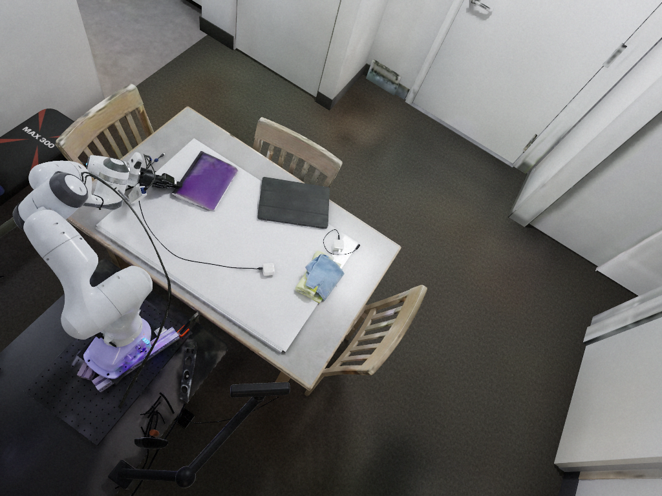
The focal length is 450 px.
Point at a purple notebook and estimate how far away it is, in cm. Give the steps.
Pixel: (213, 181)
Opposite edges: (186, 170), (224, 193)
Apparent size = sqrt((224 - 186)^2 + (193 - 170)^2) = 44 px
True size: about 18.8 cm
Depth = focal length * true size / apparent size = 450 * 18.8 / 44 = 192.3 cm
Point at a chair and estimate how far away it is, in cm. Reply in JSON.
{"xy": [410, 296], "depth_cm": 182.6}
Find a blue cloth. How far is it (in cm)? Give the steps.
Pixel: (331, 275)
Opposite edges: (308, 263), (335, 286)
Apparent size = sqrt((335 - 308)^2 + (286 - 263)^2) = 35 px
True size: about 14.5 cm
Depth = focal length * true size / apparent size = 450 * 14.5 / 35 = 186.4 cm
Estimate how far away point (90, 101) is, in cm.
277.9
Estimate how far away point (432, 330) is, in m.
2.713
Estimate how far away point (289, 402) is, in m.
2.340
